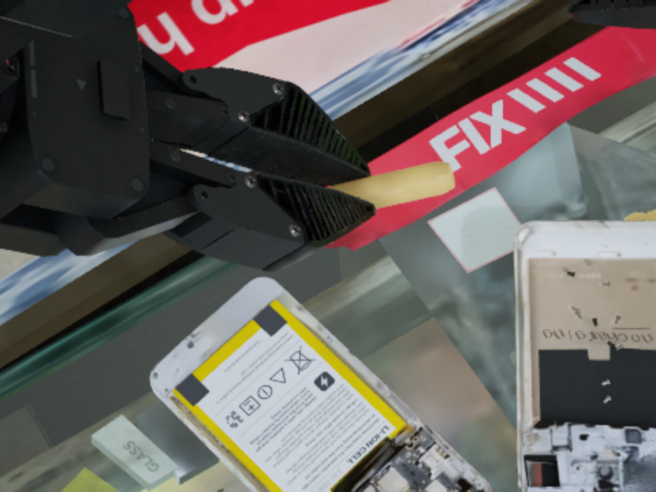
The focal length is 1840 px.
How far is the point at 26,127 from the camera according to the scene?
1.963 feet

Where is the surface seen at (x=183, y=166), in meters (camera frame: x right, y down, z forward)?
(-0.051, -0.028, 0.655)

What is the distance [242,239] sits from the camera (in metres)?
0.673

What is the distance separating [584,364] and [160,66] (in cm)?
27.8

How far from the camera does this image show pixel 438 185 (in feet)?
2.353

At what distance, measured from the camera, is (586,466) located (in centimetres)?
82.2

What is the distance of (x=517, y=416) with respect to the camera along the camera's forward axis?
0.832m

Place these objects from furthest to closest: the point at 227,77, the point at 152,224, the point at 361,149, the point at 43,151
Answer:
the point at 361,149 → the point at 227,77 → the point at 152,224 → the point at 43,151

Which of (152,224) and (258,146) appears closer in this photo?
(152,224)

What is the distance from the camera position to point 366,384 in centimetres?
84.5

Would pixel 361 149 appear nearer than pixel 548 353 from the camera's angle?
No

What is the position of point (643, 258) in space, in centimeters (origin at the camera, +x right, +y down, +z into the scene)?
(14.9, 0.6, 87.0)

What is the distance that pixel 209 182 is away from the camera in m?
0.663

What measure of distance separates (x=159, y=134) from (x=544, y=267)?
10.13 inches

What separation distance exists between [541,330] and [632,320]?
42 millimetres

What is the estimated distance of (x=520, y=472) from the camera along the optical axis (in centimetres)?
82.1

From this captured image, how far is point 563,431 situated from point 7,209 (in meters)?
0.318
